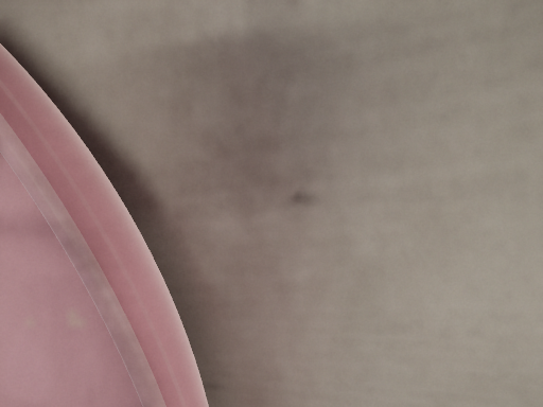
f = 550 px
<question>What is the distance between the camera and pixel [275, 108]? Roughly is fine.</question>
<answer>The scene depth at pixel [275, 108] is 0.08 m.</answer>
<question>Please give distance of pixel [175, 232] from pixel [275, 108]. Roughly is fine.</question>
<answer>Pixel [275, 108] lies at a distance from pixel [175, 232] of about 0.03 m.</answer>
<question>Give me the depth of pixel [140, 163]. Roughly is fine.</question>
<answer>Measured from the camera, pixel [140, 163] is 0.09 m away.</answer>
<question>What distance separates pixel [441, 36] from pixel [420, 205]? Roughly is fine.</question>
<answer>Pixel [441, 36] and pixel [420, 205] sit about 0.02 m from each other.</answer>
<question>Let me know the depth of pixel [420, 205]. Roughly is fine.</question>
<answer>The estimated depth of pixel [420, 205] from the camera is 0.07 m.</answer>
